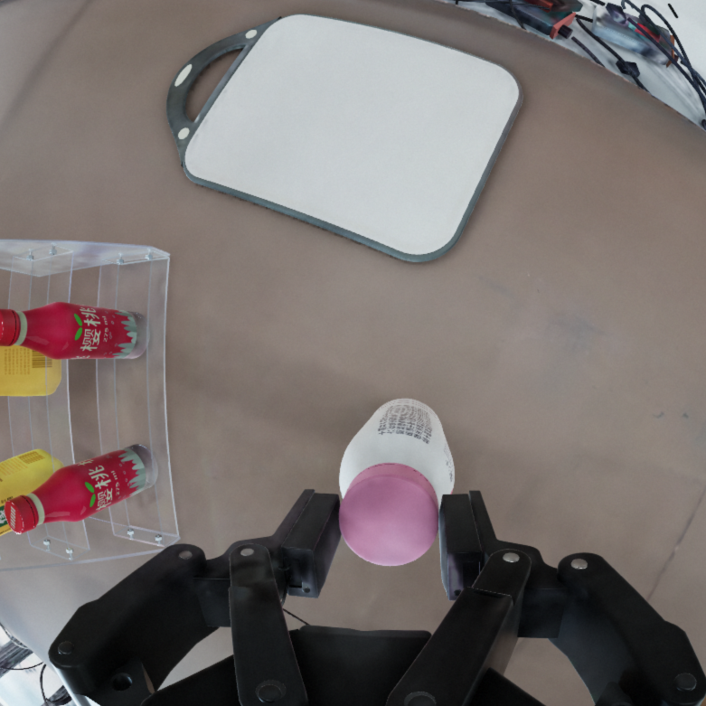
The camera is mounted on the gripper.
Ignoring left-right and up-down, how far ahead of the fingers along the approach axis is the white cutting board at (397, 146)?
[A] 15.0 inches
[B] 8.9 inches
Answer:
B
